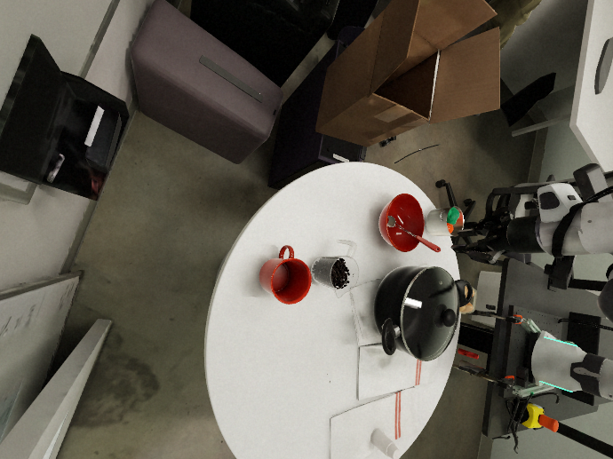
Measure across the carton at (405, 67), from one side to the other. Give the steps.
Actual span ≈ 36.8 cm
Opposite edges: (363, 31), (463, 117)
Span in pixels = √((463 − 363)² + (117 − 31)²) = 132 px
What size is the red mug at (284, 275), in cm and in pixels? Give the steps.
Actual span ≈ 10.9 cm
Opposite edges: (270, 259), (304, 297)
Span in pixels = √((304 − 270)² + (297 − 259)²) = 51 px
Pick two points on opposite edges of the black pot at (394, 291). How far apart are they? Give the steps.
Actual span ≈ 23.6 cm
Opposite edges: (389, 355), (403, 266)
Span in pixels = √((403 − 389)² + (355 − 266)²) = 90 px
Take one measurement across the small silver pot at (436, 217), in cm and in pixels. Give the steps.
Actual span ≈ 11.5 cm
Opposite edges: (426, 221), (463, 221)
Span in pixels = 463 − 426 = 37 px
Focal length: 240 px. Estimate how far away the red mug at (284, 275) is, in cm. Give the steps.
Depth = focal length × actual span ÷ span in pixels = 240 × 10.9 ÷ 51 = 51.3 cm
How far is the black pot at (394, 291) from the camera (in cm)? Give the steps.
Depth = focal length × actual span ÷ span in pixels = 240 × 23.6 ÷ 90 = 62.9 cm
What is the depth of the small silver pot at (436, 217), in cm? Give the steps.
Depth = focal length × actual span ÷ span in pixels = 240 × 11.5 ÷ 37 = 74.6 cm
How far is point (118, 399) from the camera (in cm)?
101.1
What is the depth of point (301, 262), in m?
0.486
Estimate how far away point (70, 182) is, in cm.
50.0
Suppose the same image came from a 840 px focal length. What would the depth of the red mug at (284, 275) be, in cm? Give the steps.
Depth = focal length × actual span ÷ span in pixels = 840 × 10.9 ÷ 51 = 179.5 cm
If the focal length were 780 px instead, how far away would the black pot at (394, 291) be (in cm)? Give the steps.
Depth = focal length × actual span ÷ span in pixels = 780 × 23.6 ÷ 90 = 204.5 cm
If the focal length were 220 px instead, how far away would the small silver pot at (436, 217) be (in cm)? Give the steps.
Depth = focal length × actual span ÷ span in pixels = 220 × 11.5 ÷ 37 = 68.4 cm
